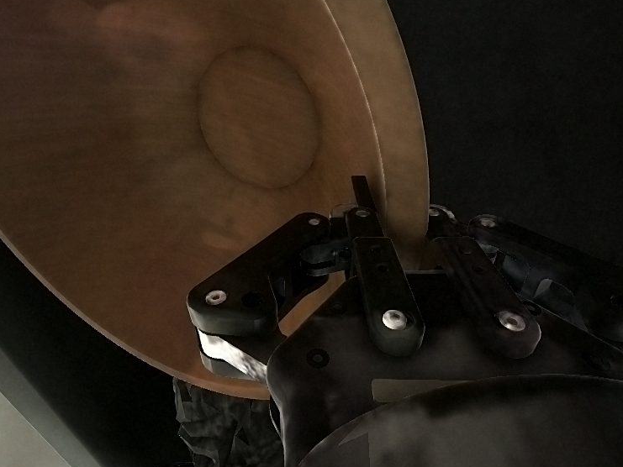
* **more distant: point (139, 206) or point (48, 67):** Point (139, 206)
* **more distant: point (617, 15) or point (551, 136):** Point (551, 136)
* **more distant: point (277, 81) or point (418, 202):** Point (277, 81)
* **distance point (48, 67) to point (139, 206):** 11.6 cm
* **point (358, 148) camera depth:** 19.3 cm
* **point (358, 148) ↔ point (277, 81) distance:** 11.0 cm
